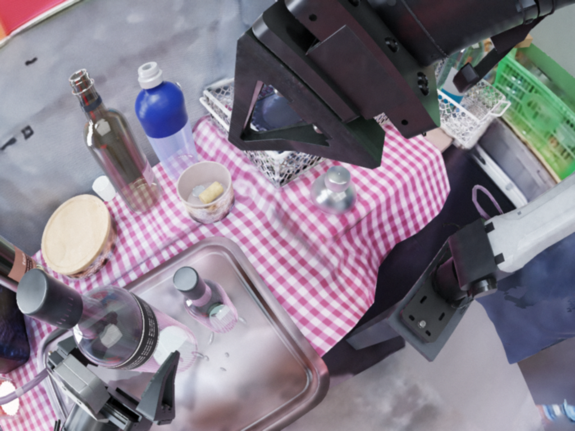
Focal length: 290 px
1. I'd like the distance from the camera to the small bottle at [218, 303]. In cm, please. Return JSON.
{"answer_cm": 29.1}
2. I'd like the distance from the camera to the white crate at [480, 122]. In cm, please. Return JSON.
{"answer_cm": 48.3}
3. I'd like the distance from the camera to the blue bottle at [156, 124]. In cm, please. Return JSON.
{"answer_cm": 39.1}
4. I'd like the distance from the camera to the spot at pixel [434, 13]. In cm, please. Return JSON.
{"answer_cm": 7.0}
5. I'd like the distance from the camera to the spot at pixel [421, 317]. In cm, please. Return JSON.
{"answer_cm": 37.4}
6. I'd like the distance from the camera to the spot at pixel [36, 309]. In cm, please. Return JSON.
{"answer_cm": 11.8}
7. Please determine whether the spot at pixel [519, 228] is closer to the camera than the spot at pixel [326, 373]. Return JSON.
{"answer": true}
